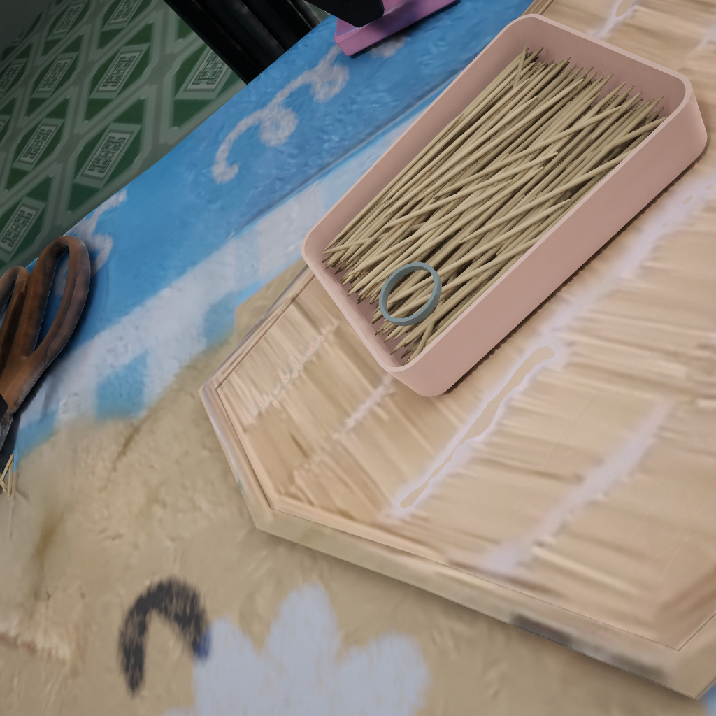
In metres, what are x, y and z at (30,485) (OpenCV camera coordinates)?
(-0.165, 0.064, 0.335)

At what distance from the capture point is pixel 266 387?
0.823 ft

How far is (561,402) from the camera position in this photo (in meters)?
0.178

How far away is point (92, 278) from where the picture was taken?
393mm

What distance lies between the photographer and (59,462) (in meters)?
0.328

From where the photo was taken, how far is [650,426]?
0.161 m

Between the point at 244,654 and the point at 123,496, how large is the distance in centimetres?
10.3

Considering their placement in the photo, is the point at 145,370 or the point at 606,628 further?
the point at 145,370

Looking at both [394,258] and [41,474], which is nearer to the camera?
[394,258]

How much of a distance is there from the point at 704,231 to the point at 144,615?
225 mm

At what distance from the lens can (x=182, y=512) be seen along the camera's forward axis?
25.9 centimetres

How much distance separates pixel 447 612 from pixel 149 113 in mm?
2035

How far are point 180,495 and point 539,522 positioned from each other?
0.151 metres

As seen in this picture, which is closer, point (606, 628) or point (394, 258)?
point (606, 628)

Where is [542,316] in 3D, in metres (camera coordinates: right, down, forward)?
(0.053, -0.012, 0.192)

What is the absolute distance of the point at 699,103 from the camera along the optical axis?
0.190 m

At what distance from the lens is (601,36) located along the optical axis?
22.3 centimetres
